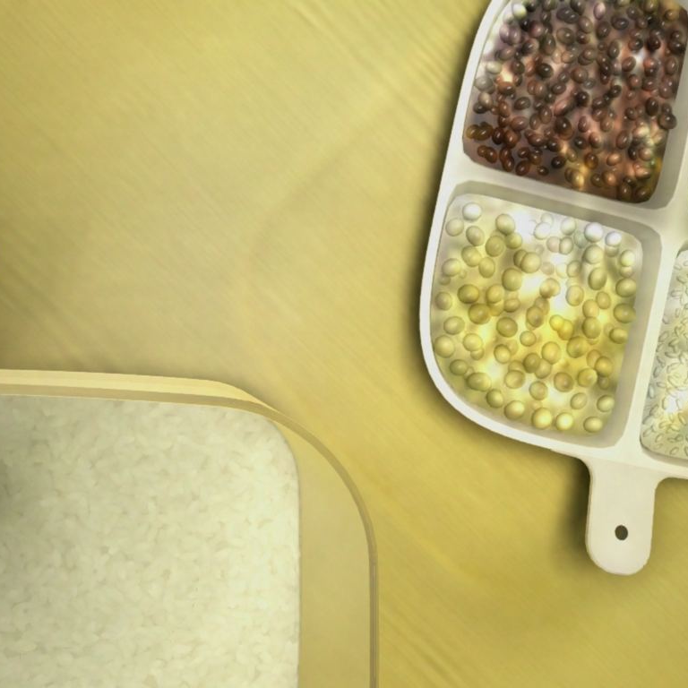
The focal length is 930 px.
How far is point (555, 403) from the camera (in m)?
0.312
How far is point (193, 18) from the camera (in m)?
0.299
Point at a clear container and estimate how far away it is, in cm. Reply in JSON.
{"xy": [348, 560], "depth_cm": 21.3}
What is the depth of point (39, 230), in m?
0.292
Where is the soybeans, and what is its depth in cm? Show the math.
Location: (525, 388)
Edges: (510, 420), (543, 358)
Apparent size = sqrt((543 - 510)**2 + (420 - 358)**2) = 70 px
True size ~ 2.3 cm
Depth = focal length * true size / apparent size = 930 * 2.3 / 70 = 30.6 cm
